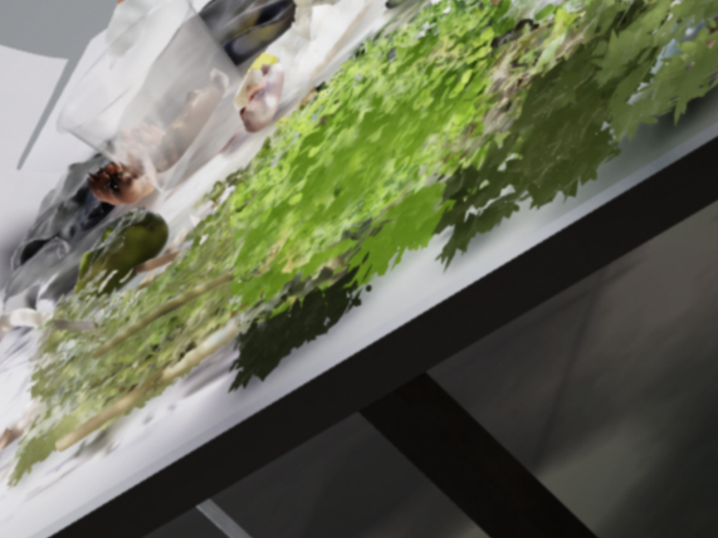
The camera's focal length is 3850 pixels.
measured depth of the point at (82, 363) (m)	2.20
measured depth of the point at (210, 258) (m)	2.14
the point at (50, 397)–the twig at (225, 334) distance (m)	0.16
